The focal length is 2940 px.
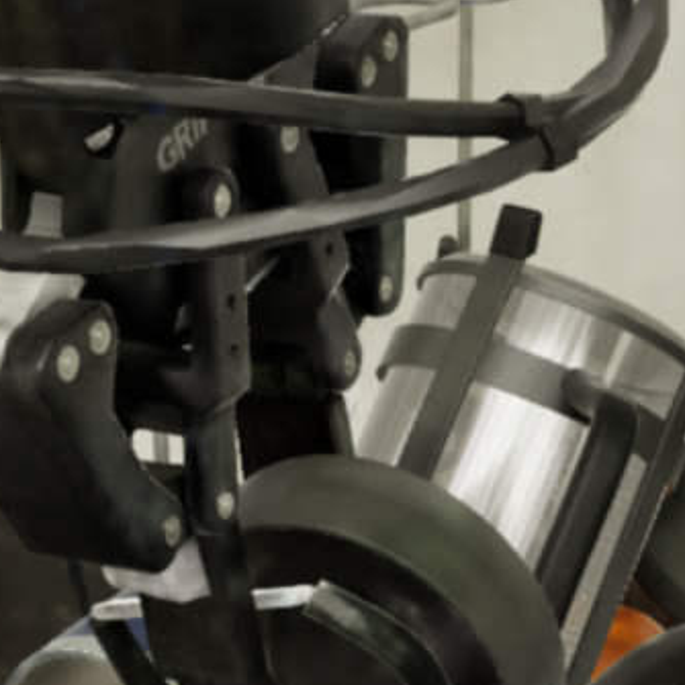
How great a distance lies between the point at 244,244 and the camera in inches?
15.50

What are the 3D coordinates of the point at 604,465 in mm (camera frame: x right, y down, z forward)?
(73, 34, 823)

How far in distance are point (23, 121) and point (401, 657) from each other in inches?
5.09

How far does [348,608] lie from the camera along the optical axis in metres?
0.55

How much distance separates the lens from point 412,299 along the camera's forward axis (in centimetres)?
110.5

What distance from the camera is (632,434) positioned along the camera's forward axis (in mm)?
829

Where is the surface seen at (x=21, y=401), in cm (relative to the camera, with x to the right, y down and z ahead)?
(-5.2, 1.0, 48.3)

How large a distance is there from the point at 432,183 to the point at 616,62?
4.7 centimetres

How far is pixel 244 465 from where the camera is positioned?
590mm

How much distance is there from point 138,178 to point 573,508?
13.38 inches

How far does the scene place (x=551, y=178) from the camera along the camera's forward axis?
105.7 centimetres

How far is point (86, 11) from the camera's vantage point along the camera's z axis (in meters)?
0.48

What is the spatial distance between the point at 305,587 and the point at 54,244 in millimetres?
176

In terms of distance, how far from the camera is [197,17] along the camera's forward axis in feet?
1.58

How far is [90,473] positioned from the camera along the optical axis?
0.50 meters

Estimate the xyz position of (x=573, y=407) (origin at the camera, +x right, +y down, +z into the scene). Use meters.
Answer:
(0.069, 0.020, 0.880)
